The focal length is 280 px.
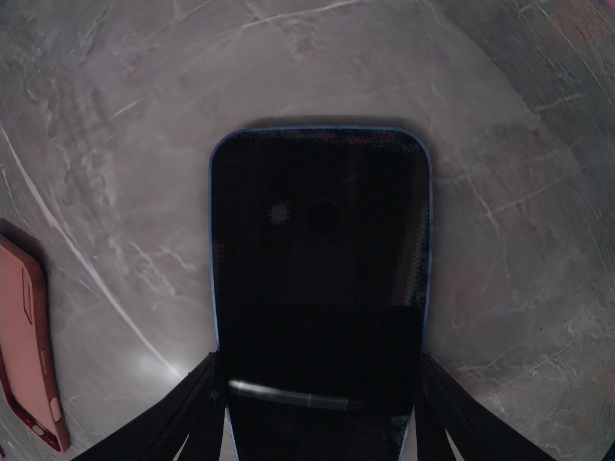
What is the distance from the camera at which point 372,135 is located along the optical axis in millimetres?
83

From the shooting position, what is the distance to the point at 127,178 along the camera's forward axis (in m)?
0.097

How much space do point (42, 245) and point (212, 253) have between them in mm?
106

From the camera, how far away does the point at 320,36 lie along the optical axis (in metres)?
0.091

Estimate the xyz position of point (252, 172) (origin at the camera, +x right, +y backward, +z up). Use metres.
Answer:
(-0.017, -0.086, 0.018)

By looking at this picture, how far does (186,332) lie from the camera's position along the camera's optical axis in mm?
98

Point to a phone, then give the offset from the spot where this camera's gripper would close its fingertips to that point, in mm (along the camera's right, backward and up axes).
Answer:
[312, 377], offset (-3, 5, 0)

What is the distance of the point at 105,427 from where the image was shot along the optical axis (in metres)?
0.105

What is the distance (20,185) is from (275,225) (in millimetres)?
156

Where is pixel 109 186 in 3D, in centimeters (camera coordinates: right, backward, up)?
(-8.3, -9.7, 1.8)

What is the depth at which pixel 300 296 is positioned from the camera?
3.43 inches

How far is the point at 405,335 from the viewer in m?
0.086

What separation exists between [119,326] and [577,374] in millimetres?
239

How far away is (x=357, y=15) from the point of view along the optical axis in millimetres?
90

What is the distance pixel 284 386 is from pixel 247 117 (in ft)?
0.316
